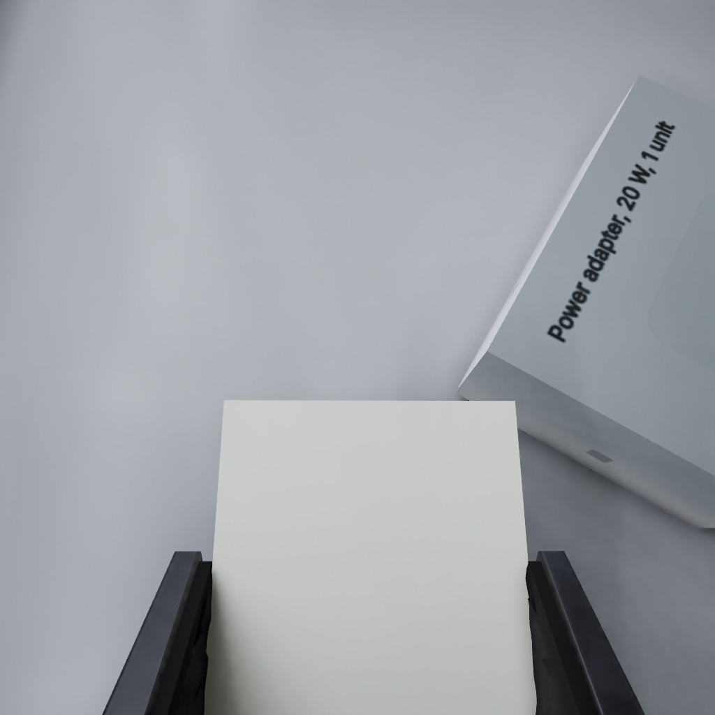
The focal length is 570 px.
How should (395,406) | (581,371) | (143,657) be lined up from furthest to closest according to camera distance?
1. (581,371)
2. (395,406)
3. (143,657)

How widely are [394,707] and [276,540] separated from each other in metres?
0.03

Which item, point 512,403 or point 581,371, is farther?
point 581,371

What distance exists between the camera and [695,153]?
157 millimetres

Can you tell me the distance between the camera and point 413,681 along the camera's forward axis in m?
0.08

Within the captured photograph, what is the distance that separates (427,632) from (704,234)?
0.13 m

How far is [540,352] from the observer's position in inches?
5.53

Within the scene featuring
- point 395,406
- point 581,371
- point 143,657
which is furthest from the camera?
point 581,371

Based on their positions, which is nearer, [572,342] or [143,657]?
[143,657]

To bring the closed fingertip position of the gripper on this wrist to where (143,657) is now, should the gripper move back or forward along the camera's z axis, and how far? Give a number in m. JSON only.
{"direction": "back", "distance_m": 0.021}

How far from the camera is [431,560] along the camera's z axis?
0.09m

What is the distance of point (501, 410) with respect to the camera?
0.310 ft

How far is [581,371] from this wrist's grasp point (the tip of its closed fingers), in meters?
0.08

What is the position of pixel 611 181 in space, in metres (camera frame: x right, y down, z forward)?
(0.069, -0.048, 0.154)

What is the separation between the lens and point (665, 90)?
16.3 cm

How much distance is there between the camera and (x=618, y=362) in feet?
0.46

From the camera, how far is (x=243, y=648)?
84 mm

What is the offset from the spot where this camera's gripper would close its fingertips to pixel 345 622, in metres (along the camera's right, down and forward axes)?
(-0.004, -0.002, -0.009)

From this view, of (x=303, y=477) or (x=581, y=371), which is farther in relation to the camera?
(x=581, y=371)

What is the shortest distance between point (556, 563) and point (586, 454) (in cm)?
9.0

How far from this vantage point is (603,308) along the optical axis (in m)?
0.14

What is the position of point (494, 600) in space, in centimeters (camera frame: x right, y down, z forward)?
(2.1, 3.7, 8.6)

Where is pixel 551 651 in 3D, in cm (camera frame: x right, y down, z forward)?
(2.6, 3.9, 7.6)

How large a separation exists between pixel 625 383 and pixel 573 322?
19mm

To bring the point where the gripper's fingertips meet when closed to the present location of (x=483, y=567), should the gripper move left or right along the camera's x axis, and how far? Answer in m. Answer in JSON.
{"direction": "right", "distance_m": 0.017}

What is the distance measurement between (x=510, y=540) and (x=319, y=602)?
0.101 feet

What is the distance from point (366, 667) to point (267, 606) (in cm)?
1.7
